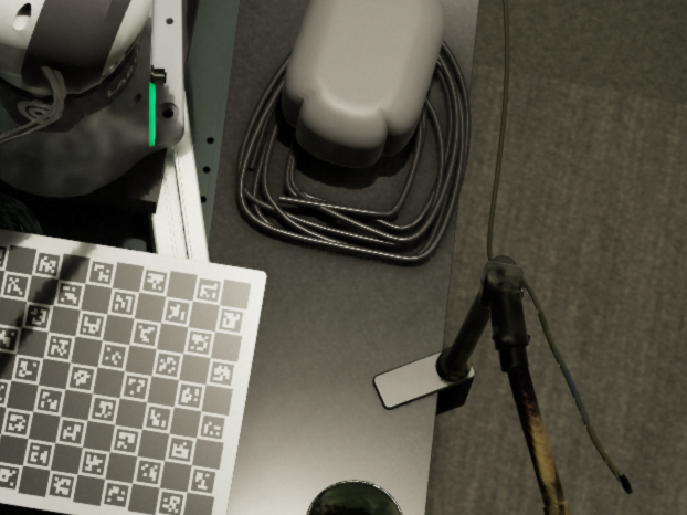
Depth to the white case at (336,112), please. 1.94m
Depth to the spot at (186,429), please. 1.87m
Depth to the cable coil at (455,145), please. 2.02m
Depth to the spot at (483,429), please. 2.75m
Depth to the spot at (568,177), please. 2.88m
Depth to the spot at (96,354), please. 1.88m
